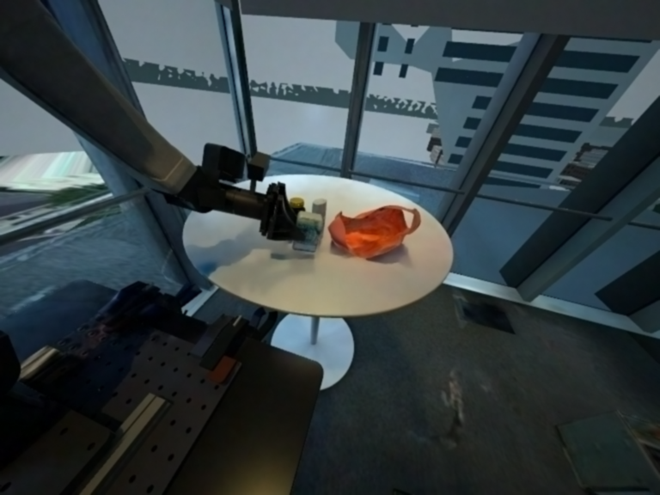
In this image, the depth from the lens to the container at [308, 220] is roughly 42.8 centimetres.
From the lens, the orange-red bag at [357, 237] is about 61.0 centimetres away.
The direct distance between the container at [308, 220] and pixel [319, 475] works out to 124.1 centimetres.
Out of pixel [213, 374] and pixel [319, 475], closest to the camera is pixel [213, 374].
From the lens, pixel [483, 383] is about 129.1 centimetres away.
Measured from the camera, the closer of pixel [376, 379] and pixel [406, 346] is pixel [376, 379].
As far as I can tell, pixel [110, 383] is 28.5 centimetres from the camera.
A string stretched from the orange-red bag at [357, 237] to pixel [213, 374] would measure 47.1 centimetres.
